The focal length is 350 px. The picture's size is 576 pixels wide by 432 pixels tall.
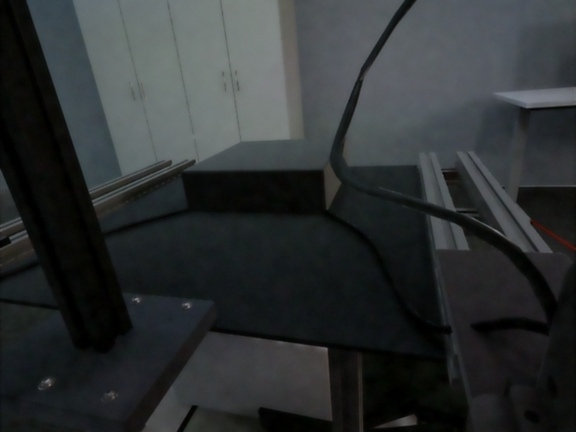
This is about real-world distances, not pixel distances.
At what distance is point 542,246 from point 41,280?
1.744 ft

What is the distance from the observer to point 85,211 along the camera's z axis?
0.773 feet

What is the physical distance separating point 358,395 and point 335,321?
12.1 cm

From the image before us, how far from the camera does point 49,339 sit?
0.910 ft

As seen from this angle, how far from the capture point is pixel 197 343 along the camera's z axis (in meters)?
0.28

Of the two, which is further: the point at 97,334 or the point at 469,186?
the point at 469,186

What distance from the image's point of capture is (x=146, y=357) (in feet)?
0.82

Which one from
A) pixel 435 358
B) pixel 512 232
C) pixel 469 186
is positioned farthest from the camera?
pixel 469 186

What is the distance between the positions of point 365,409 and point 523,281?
351 millimetres

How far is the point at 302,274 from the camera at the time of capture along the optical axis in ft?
1.18

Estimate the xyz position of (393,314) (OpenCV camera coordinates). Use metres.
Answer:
(0.088, 0.083, 0.290)

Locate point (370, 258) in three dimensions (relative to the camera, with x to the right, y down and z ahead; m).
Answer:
(0.090, 0.046, 0.379)

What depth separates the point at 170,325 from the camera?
279 mm

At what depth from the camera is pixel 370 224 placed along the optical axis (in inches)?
18.09

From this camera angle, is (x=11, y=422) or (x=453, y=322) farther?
(x=11, y=422)

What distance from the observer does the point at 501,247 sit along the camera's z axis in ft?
0.39

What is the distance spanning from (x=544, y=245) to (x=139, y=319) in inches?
14.56

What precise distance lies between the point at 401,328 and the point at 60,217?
0.837 feet

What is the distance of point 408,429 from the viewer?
49.0 cm

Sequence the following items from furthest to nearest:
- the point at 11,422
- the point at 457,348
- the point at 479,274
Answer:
the point at 11,422 → the point at 479,274 → the point at 457,348

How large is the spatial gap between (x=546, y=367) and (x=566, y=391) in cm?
1.6

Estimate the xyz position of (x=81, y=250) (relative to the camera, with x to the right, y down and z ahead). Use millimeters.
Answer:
(-139, 23, 234)
